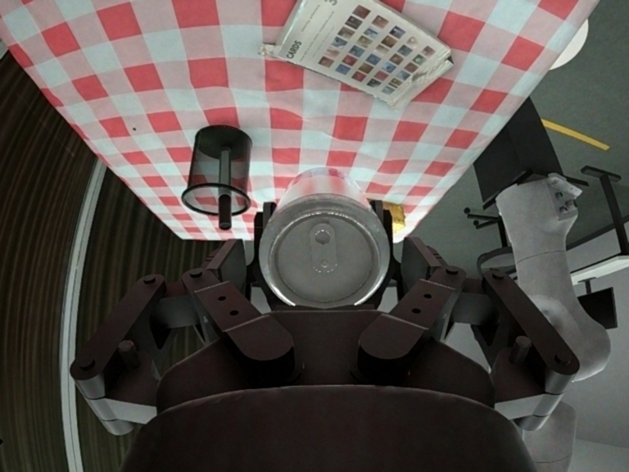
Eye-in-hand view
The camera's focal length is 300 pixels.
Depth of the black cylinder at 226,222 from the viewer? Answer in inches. Around 12.1 in.
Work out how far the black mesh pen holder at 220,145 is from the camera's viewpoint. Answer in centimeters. Around 34.8 cm.
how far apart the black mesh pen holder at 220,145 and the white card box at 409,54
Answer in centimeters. Around 24.1 cm.
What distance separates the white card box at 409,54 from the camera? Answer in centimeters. Around 24.1 cm.
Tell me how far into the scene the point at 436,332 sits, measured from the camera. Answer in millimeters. Around 89 mm.
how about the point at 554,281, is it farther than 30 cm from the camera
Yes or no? Yes.
